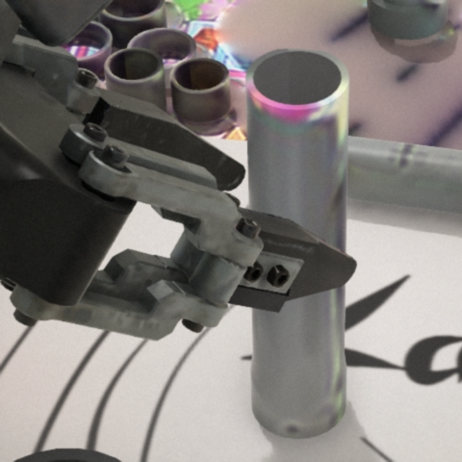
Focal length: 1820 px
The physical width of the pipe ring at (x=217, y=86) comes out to 2.1 centimeters.
